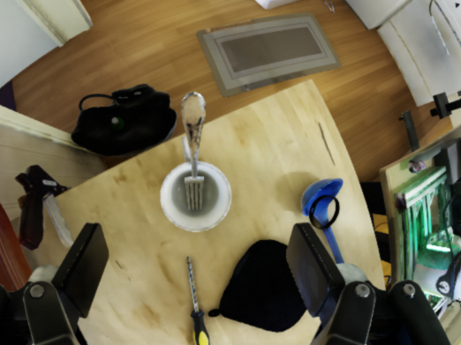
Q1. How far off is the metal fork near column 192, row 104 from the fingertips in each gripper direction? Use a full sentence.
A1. The three-part move needed to put the fingertips on the metal fork near column 192, row 104 is 0.2 inches left, 1.6 inches up and 4.4 inches forward.

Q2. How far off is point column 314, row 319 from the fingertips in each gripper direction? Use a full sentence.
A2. The three-part move needed to put the fingertips on point column 314, row 319 is 9.1 inches right, 13.7 inches down and 4.4 inches forward.

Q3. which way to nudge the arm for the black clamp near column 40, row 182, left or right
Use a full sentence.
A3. With the gripper as reference, the black clamp near column 40, row 182 sits to the left.

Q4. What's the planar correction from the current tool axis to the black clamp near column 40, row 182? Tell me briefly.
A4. Shift 10.4 inches left and 3.4 inches down.

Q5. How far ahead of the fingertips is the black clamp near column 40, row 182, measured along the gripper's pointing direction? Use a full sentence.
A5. Along the tool axis, the black clamp near column 40, row 182 sits beyond the tool tip by 8.0 inches.

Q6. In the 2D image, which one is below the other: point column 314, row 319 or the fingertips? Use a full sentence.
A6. Point column 314, row 319 appears below the fingertips in the 2D image.

